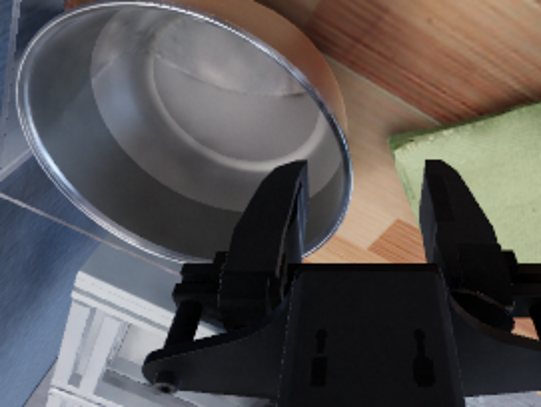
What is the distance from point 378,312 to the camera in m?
0.081

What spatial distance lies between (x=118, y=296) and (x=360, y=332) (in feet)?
1.040

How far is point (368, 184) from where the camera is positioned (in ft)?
0.712

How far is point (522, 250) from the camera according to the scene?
0.684ft

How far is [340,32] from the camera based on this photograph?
0.167m

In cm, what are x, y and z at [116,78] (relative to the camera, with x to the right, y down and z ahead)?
(-6.3, -5.6, 20.6)

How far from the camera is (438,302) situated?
80 mm

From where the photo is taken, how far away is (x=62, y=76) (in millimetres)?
182

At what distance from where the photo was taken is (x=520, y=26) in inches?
5.56

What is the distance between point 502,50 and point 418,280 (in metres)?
0.112

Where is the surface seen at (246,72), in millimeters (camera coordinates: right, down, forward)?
(-8, -57, 193)

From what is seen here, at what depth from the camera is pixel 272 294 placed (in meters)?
0.122

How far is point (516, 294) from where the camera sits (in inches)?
4.44

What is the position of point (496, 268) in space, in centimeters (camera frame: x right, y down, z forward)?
(5.7, 1.6, 10.9)
